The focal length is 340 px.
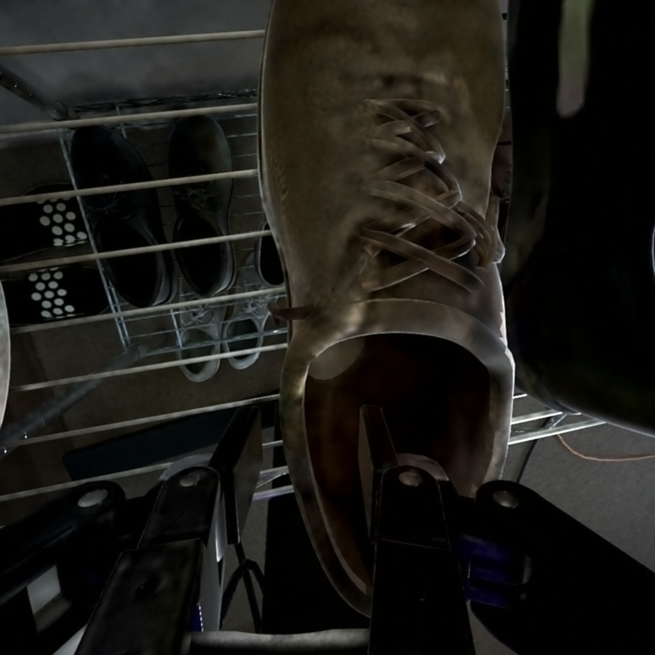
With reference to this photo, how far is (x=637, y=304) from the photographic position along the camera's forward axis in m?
0.130

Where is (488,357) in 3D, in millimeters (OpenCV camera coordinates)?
(48, 9, 101)

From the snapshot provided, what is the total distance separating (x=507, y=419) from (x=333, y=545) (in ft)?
0.243

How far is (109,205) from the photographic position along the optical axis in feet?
1.480

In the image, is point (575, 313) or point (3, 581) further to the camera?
point (575, 313)

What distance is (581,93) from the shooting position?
0.464 ft

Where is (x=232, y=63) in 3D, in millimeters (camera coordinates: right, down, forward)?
(-143, -397, 507)

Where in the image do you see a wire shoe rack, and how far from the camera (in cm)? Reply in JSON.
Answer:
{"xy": [28, 92], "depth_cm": 43.1}

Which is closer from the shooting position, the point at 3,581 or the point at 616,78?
the point at 3,581

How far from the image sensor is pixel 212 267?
554mm

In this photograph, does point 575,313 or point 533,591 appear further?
point 575,313

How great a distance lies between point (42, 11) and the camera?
0.355 metres

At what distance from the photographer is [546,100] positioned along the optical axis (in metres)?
0.156

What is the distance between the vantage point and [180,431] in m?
0.741

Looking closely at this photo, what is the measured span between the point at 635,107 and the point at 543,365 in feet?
0.372

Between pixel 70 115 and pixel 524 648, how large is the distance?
0.727 meters

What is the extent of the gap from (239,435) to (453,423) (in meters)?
0.101

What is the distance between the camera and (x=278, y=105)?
0.115 metres
